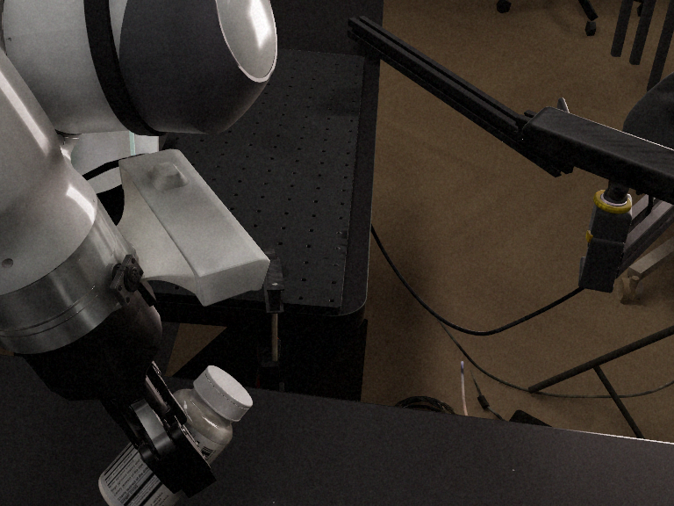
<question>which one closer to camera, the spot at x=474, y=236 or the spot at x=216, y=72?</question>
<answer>the spot at x=216, y=72</answer>
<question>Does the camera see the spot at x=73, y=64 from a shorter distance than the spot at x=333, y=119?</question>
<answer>yes</answer>
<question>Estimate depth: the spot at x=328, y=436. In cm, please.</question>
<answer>76.0 centimeters.</answer>
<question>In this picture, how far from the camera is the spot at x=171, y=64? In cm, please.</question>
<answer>It's about 43.1 centimeters away.</answer>
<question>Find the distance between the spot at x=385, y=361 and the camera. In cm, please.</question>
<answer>About 194.3 centimeters.</answer>
